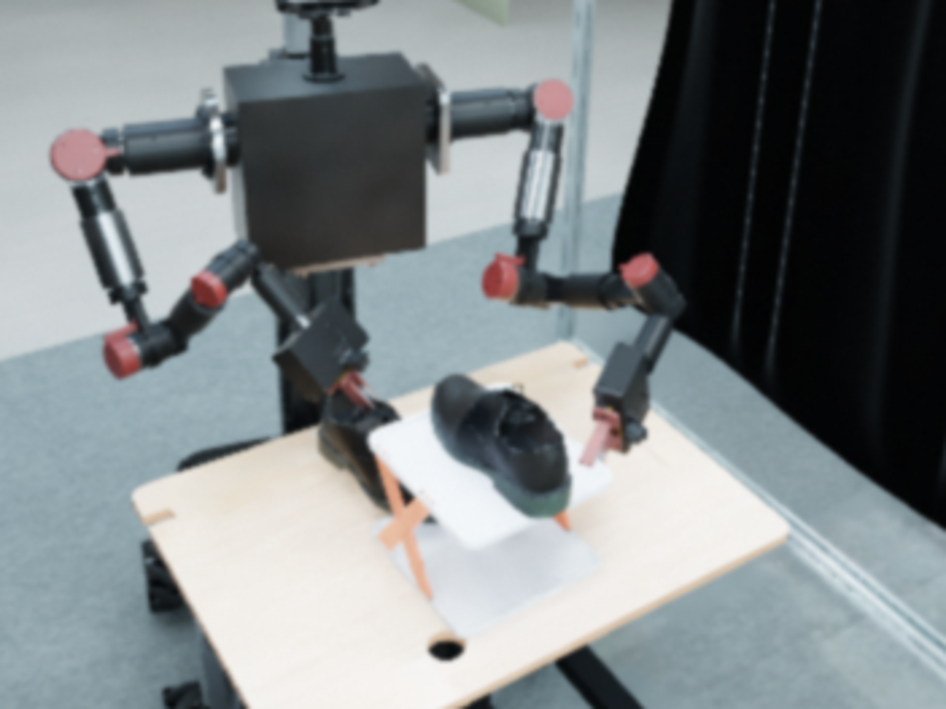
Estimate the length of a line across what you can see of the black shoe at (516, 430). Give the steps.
True size ≈ 11.5 cm
Edges: (477, 470), (540, 407)
Apparent size = √((540 - 477)² + (470 - 407)²) = 89 px
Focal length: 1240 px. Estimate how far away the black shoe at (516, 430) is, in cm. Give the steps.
Distance = focal length · true size / apparent size = 1240 · 11.5 / 89 = 160.2 cm
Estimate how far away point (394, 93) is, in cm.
195.4
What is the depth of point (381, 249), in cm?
206.3
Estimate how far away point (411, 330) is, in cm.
358.8
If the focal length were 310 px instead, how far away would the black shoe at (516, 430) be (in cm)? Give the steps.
Distance = focal length · true size / apparent size = 310 · 11.5 / 89 = 40.1 cm
